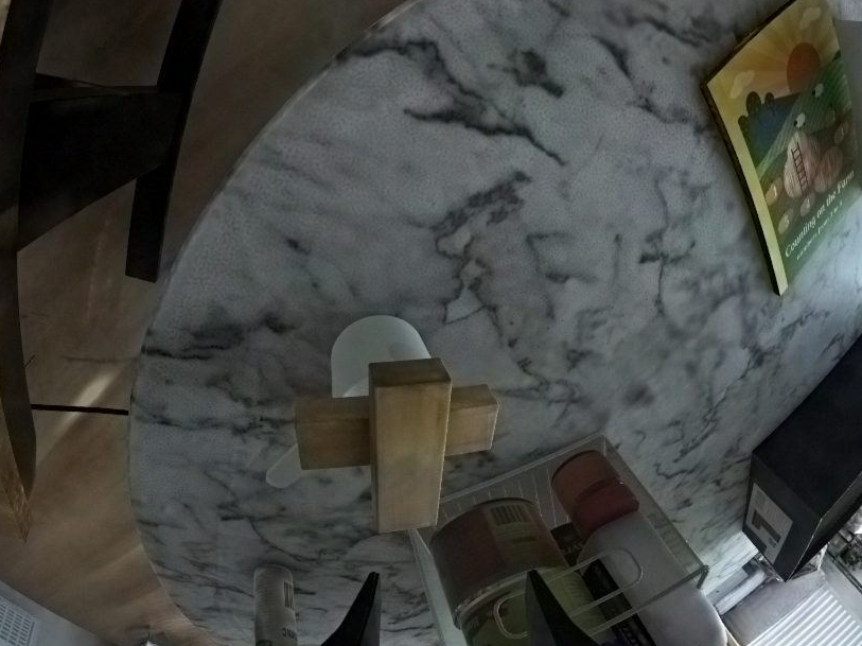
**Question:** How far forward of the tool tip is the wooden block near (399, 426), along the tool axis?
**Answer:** 2 centimetres

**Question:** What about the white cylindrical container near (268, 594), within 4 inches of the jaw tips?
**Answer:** No

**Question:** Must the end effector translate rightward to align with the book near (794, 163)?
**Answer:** Yes

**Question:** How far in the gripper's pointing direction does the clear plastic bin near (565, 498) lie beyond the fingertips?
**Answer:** 13 centimetres

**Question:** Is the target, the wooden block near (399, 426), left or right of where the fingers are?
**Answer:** Left

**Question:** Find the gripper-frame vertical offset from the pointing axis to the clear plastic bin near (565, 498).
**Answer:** 4 centimetres down

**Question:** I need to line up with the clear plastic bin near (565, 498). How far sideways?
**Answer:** 7 centimetres right

